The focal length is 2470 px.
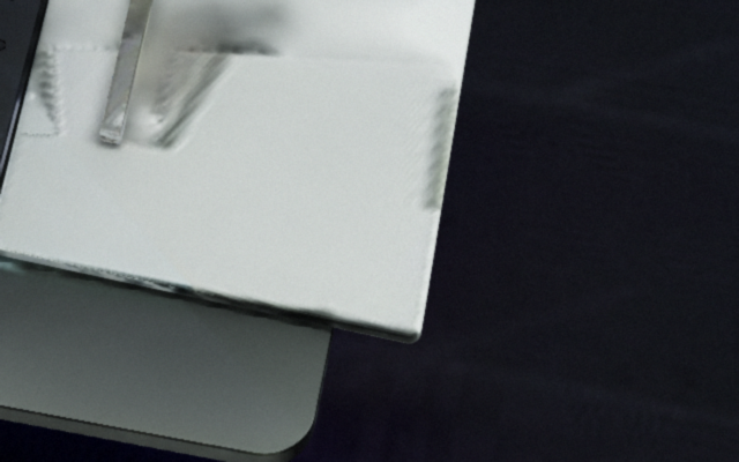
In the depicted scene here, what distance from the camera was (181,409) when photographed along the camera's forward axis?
3.366ft

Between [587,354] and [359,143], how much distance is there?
3.181 ft

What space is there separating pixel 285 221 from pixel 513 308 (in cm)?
98.6

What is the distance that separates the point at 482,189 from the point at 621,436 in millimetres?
241

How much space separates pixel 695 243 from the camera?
206.1cm

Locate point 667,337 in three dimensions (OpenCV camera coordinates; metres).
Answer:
(0.245, 0.088, 2.025)

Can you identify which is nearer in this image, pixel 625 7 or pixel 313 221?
pixel 313 221

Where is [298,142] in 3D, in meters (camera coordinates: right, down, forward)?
(-0.031, -0.038, 1.071)

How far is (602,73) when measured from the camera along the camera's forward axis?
6.961 ft

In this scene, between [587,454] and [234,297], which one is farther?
[587,454]

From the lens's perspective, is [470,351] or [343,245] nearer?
[343,245]

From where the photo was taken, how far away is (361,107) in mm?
1080

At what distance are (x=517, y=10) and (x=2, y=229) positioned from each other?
3.764 ft

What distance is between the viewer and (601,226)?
6.766 feet

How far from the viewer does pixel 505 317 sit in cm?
202.4

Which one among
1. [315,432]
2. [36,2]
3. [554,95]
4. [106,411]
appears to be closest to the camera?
[106,411]

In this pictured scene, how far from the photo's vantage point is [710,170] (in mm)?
2090

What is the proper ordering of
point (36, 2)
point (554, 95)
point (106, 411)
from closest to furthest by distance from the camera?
point (106, 411)
point (36, 2)
point (554, 95)

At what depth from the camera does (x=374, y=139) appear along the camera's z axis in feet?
3.523

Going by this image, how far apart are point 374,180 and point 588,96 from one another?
1067 mm

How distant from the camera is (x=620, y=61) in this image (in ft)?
6.980

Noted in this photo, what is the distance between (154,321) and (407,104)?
14.8 centimetres

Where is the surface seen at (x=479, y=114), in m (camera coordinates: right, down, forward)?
(0.094, -0.099, 2.098)
